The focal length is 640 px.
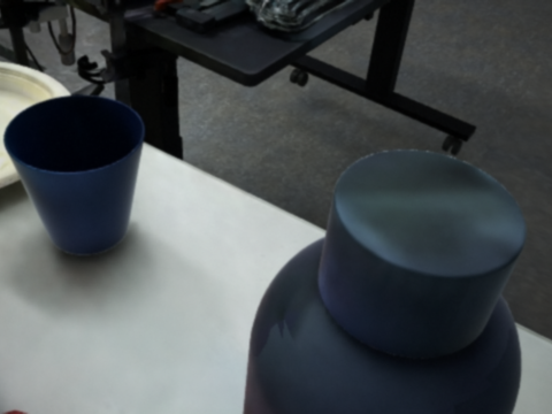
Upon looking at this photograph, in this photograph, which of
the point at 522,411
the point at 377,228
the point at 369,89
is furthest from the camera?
the point at 369,89

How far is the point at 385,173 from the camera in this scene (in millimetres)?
148

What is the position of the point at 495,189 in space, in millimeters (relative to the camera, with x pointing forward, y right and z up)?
(147, 50, 4)

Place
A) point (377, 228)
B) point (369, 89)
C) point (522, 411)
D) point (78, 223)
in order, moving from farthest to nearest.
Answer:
point (369, 89), point (78, 223), point (522, 411), point (377, 228)

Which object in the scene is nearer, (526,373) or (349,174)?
(349,174)

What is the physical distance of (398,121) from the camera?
2157 mm

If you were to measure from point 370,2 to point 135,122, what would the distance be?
0.61m

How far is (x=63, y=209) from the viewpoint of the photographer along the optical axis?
0.38m

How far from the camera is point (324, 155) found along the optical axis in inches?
77.88

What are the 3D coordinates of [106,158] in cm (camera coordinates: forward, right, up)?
(43.4, -11.4, 3.3)

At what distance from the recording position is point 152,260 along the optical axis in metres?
0.42

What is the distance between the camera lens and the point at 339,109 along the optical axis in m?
2.18

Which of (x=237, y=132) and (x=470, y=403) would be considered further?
(x=237, y=132)

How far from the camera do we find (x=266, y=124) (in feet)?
6.81

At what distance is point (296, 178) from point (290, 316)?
1.73 meters

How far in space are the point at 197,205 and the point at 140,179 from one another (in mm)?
50

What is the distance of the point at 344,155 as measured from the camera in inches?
78.21

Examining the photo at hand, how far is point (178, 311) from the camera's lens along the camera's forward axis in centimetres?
39.2

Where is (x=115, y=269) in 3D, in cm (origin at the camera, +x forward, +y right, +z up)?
(41.2, -10.2, -4.0)

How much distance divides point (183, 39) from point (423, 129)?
147.0cm

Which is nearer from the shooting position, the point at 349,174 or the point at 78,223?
the point at 349,174

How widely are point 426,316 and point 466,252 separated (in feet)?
0.05
